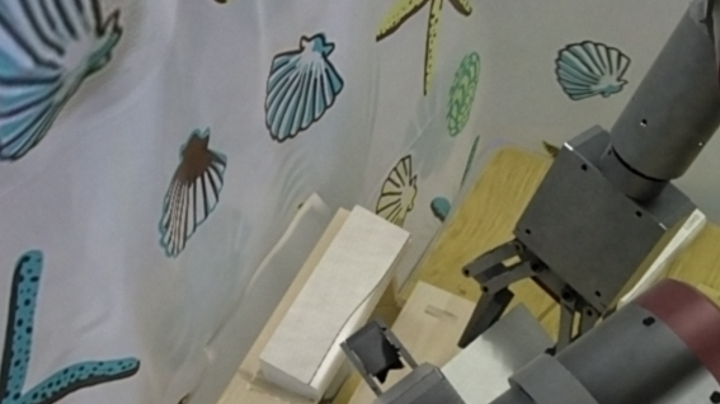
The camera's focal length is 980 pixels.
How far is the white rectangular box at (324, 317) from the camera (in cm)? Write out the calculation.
Physical size ≈ 16.3 cm
Opposite edges: (284, 387), (383, 218)
Size in the image = √((383 - 284)² + (387 - 218)²) = 196 px
Depth = focal length × physical size / size in the image = 980 × 16.3 / 196 = 81.5 cm
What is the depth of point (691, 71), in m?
0.510
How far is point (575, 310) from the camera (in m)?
0.653
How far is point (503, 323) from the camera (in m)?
0.737
